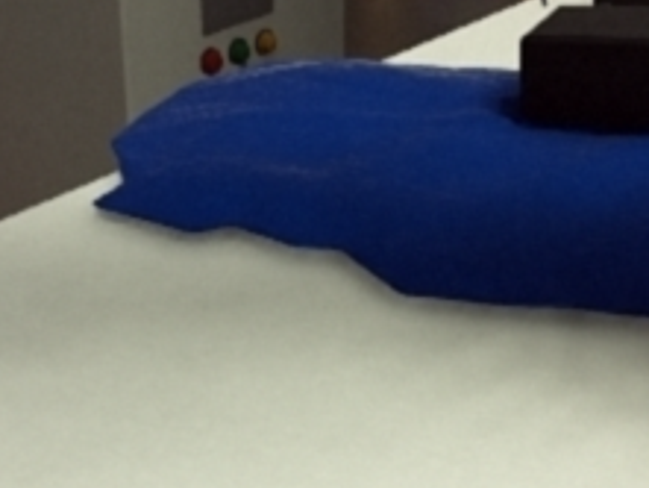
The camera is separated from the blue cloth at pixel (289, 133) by 53.6 centimetres.
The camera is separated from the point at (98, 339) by 41.5 centimetres.
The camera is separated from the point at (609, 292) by 42.9 centimetres.
